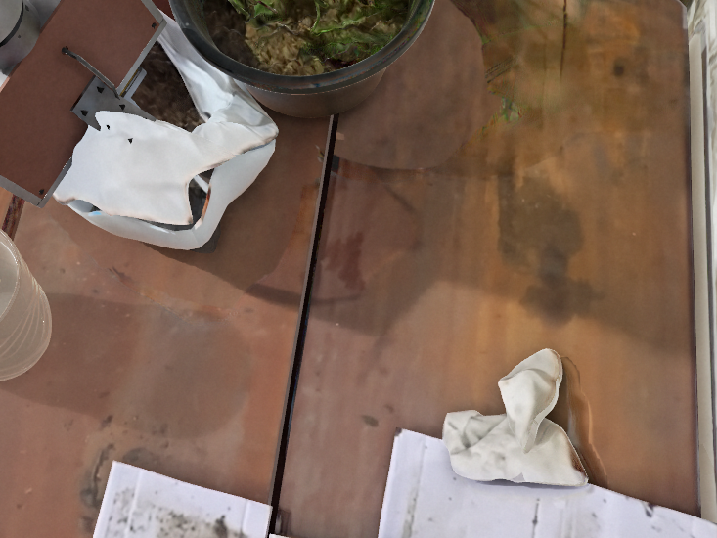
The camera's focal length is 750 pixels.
Q1. Depth of the potted plant at (285, 26) from the viewer?
A1. ~0.583 m.

Q2. Estimate how far from the lens the spot at (139, 199) is.
A2. ~0.496 m.

Q3. Length of the straight line joining the crumpled off-white cloth at (487, 445) and the potted plant at (285, 26)?
A3. ~0.349 m.

